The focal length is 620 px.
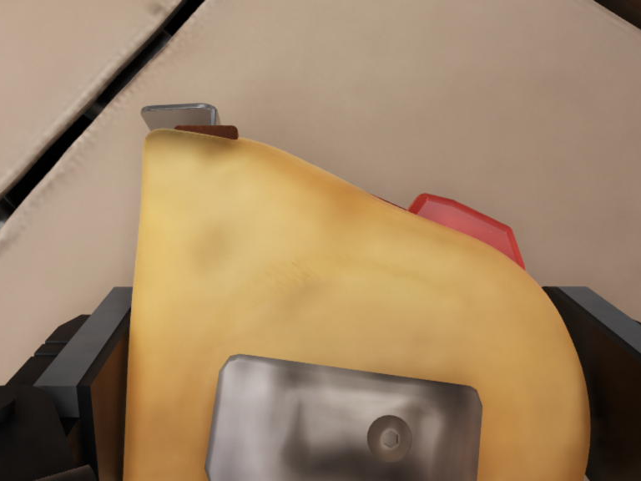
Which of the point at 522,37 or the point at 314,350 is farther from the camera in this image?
the point at 522,37

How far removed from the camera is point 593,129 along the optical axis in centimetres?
15.8

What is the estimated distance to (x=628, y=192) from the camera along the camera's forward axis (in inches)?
6.06

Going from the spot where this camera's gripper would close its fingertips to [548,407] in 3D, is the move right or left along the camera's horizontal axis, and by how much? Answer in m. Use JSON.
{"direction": "right", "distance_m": 0.026}

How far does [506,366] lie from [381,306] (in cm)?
1.9

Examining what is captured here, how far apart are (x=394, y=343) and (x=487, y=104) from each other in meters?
0.094

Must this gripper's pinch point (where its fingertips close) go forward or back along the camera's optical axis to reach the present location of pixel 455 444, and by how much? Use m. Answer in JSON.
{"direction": "back", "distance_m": 0.028}

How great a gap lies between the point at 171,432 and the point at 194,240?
0.026 meters

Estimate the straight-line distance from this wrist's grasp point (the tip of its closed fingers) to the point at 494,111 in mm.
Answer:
80

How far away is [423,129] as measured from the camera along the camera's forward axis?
155mm

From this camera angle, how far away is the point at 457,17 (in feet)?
0.534

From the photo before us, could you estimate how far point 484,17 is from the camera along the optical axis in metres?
0.163

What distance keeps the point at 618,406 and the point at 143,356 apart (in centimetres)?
6.3

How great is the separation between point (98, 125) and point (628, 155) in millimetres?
131

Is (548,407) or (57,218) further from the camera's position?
(57,218)

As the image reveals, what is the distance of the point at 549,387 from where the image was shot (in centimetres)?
8.6

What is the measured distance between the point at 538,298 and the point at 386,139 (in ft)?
0.245

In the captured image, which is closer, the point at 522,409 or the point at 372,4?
the point at 522,409

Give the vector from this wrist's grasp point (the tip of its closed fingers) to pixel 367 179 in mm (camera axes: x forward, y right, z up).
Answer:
(43, 7, 32)

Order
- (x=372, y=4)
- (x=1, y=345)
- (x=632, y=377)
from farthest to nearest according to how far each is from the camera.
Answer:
(x=372, y=4) > (x=1, y=345) > (x=632, y=377)

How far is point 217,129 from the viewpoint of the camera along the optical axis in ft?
0.304

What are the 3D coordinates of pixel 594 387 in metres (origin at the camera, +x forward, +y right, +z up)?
(0.089, 0.039, -0.021)

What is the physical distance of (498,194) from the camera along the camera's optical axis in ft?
0.503

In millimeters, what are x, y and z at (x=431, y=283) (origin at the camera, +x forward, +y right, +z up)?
(87, 16, -6)

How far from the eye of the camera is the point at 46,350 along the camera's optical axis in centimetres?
8.6

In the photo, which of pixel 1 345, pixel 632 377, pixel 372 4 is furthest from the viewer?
pixel 372 4

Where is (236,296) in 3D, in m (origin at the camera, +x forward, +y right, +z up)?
(0.085, -0.012, -0.008)
